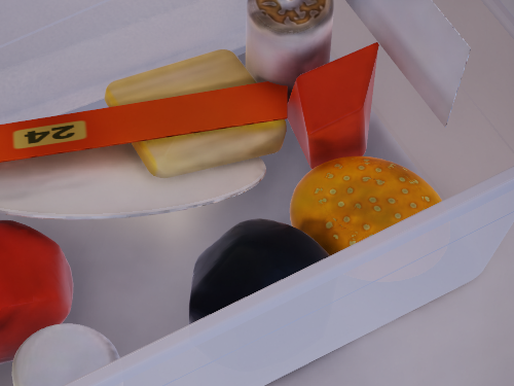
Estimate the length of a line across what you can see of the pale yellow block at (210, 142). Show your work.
Actual span ≈ 1.6 cm
Edge pixels: (208, 130), (214, 166)
Apparent span = √((214 − 208)² + (166 − 130)²) = 36 px
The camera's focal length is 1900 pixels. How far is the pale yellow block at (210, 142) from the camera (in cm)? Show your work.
Distance from the camera = focal length × actual span / apparent span = 1900 × 1.6 / 36 = 84.4 cm
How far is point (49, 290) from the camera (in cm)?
75.6
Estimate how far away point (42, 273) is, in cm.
76.0
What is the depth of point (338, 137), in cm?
81.4
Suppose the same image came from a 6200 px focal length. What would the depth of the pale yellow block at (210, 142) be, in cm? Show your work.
Distance from the camera = focal length × actual span / apparent span = 6200 × 1.6 / 36 = 275.6 cm
